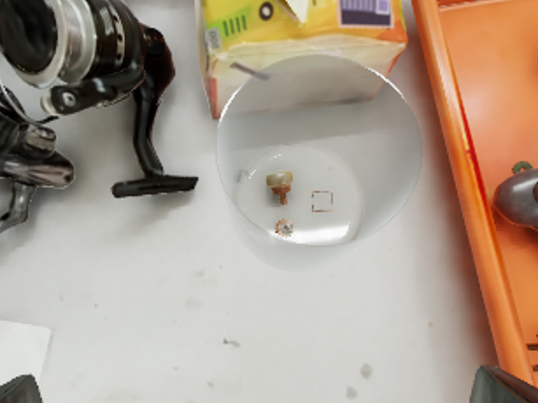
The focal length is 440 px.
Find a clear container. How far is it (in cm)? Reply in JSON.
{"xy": [316, 123], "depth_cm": 23.9}
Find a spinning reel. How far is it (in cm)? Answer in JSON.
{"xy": [113, 69], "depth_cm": 23.1}
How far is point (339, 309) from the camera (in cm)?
25.0
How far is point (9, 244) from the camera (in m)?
0.269
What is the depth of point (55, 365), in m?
0.252
